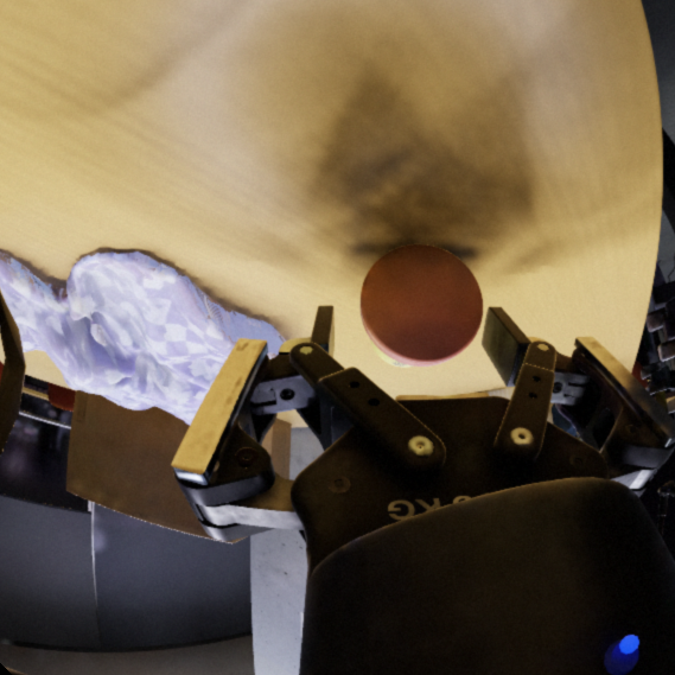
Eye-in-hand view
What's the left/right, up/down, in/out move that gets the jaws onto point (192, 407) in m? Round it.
0.17 metres to the left, 0.12 metres down and 0.06 metres forward, relative to the hand.
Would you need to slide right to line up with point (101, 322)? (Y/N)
N
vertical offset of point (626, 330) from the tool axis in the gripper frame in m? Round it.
Moving 0.04 metres down aligns it.
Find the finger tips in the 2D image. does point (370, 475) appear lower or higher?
Point (370, 475) is lower in the 2D image.
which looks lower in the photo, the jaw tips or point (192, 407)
Point (192, 407) is lower in the photo.
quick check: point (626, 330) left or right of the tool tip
Right, as far as I can tell.
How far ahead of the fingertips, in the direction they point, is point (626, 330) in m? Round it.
About 0.06 metres.
